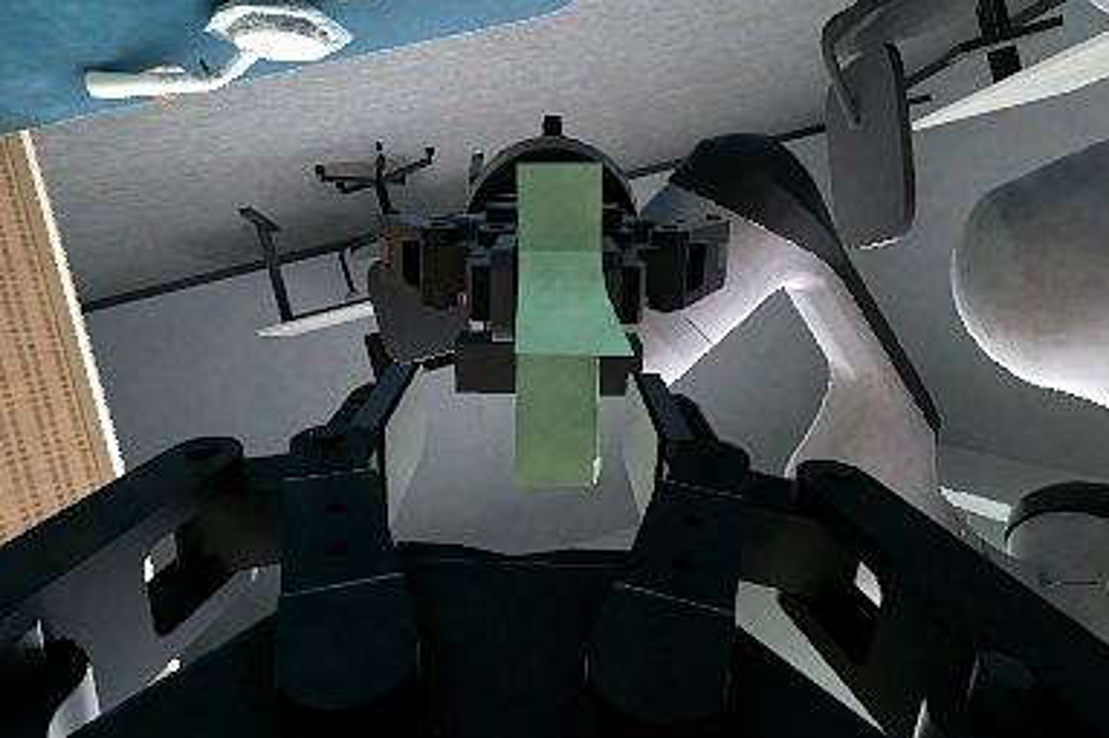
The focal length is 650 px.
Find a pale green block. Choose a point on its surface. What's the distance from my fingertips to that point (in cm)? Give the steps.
Where the fingertips would meet: pixel (524, 415), depth ≈ 15.2 cm
Pale green block: pixel (545, 415), depth ≈ 15.3 cm
Ahead = object depth - fingertip depth = 15.3 - 15.2 = 0.1 cm
Right of the fingertips ≈ 0.5 cm
Down from the fingertips ≈ 0.1 cm
Straight-line distance = sqrt(ahead^2 + right^2 + down^2) = sqrt(0.1^2 + 0.5^2 + 0.1^2) = 0.5 cm
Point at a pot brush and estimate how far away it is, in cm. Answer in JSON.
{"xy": [270, 33], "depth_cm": 48.2}
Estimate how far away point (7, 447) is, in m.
0.988
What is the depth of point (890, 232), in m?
1.848
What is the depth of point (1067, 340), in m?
0.267
